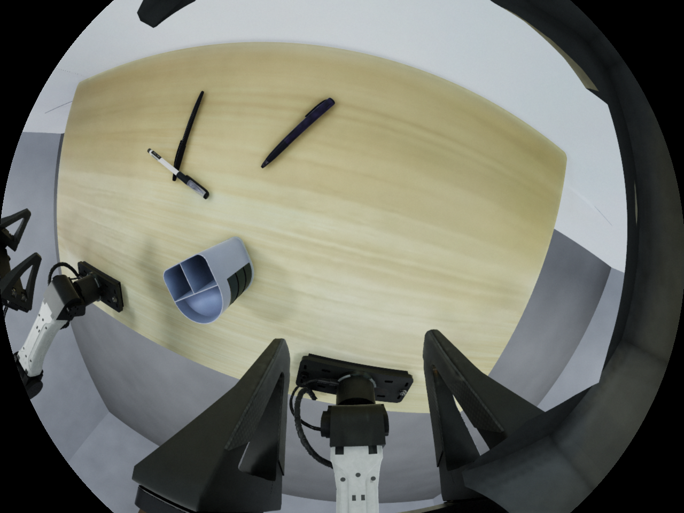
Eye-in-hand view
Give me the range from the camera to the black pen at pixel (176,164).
286 millimeters.
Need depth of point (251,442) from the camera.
70 millimeters.
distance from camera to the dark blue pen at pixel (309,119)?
271 millimeters.
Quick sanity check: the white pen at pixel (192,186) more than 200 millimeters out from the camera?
Yep.
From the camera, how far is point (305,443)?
242 millimeters.
